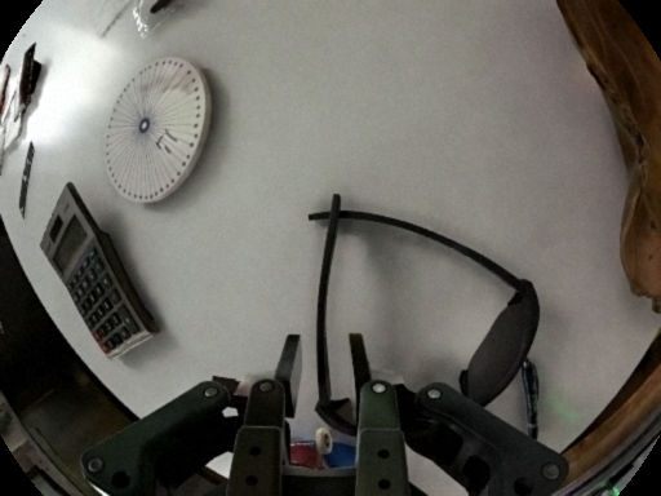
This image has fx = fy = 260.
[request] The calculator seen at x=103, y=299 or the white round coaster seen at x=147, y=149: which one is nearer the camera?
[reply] the white round coaster
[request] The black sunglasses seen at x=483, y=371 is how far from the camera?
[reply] 12.6 cm
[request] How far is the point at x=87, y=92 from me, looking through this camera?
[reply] 13.8 cm
